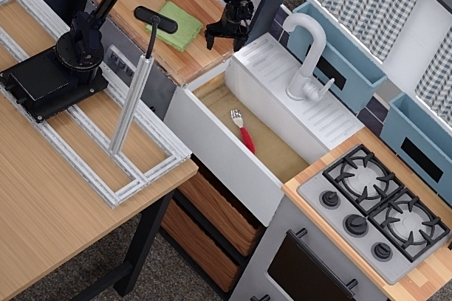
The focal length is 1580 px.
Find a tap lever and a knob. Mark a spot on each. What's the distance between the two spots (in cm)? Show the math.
Tap lever: pixel (316, 91), depth ≈ 349.5 cm
Knob: pixel (360, 229), depth ≈ 334.5 cm
Gap in the image plane ≈ 30.5 cm
Depth gap = 349.5 − 334.5 = 15.0 cm
Total distance = √(gap in the image plane² + depth gap²) = √(30.5² + 15.0²) = 34.0 cm
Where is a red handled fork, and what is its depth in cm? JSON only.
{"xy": [247, 143], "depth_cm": 354.1}
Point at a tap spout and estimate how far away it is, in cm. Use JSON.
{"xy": [321, 37], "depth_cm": 339.5}
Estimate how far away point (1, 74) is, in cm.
331.6
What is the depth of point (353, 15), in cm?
339.3
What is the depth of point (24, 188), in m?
3.206
